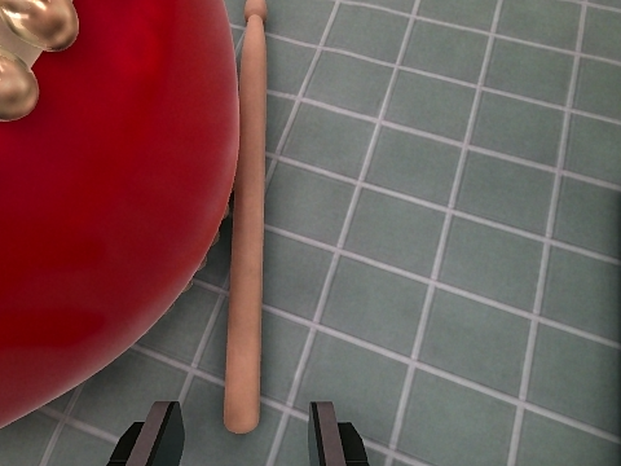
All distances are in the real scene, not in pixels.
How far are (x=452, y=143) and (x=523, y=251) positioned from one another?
0.07m

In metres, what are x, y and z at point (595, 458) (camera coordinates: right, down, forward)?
(0.120, 0.096, 0.143)

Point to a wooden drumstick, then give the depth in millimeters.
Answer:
(252, 227), 143 millimeters

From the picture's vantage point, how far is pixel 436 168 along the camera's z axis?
17.2 cm

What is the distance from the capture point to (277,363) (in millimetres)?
142

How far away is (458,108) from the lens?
18.2 cm

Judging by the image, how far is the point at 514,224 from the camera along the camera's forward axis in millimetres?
167

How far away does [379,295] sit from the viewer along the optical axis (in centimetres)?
15.3

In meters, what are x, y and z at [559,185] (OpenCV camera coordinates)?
(0.128, -0.025, 0.173)

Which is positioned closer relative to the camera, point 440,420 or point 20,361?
point 20,361

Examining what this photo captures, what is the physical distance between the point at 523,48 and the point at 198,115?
211mm

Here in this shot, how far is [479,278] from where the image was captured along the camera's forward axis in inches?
6.23

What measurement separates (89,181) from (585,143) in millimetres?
232

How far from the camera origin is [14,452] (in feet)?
0.40

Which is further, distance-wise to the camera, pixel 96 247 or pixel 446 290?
pixel 446 290

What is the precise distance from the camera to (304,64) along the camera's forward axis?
184 millimetres

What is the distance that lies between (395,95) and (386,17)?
57mm

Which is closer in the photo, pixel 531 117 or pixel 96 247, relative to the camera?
pixel 96 247
